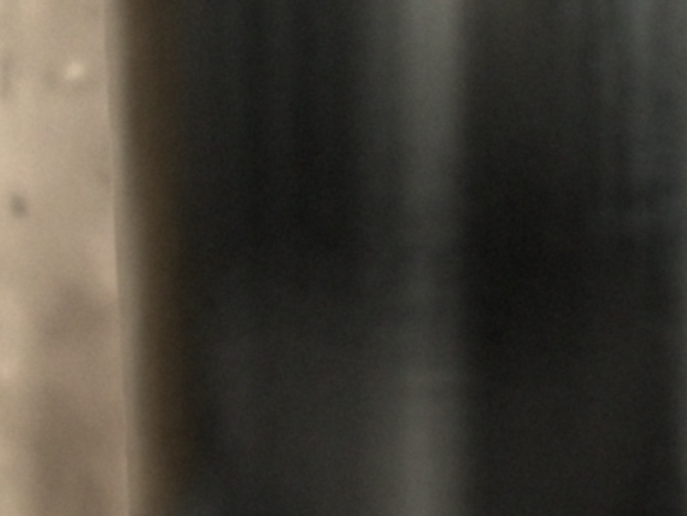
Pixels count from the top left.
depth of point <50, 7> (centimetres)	10.2
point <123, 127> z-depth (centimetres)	4.8
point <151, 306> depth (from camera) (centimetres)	4.7
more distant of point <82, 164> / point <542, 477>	point <82, 164>
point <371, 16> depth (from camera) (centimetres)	3.6
